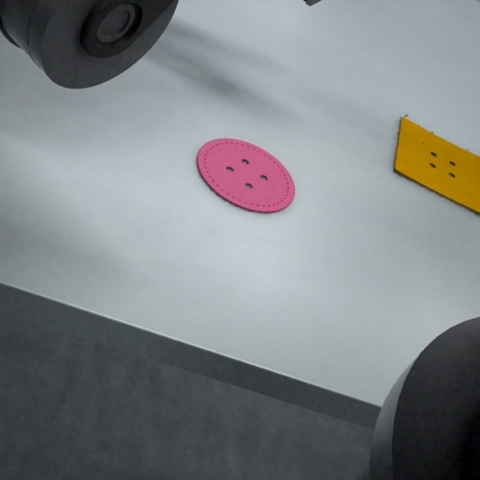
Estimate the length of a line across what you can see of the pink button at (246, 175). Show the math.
True size ≈ 8.1 cm
Opposite edges: (198, 152), (293, 199)
Size in pixels = √((293 − 198)² + (199 − 152)²) = 106 px
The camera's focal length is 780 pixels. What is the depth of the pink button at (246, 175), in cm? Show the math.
Distance from the camera = focal length × true size / size in pixels = 780 × 8.1 / 106 = 59.6 cm
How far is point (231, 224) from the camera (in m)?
0.561
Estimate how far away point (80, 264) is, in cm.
48.0
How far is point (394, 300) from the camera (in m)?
0.572
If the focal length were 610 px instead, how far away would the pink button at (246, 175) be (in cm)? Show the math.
Distance from the camera = focal length × true size / size in pixels = 610 × 8.1 / 106 = 46.6 cm
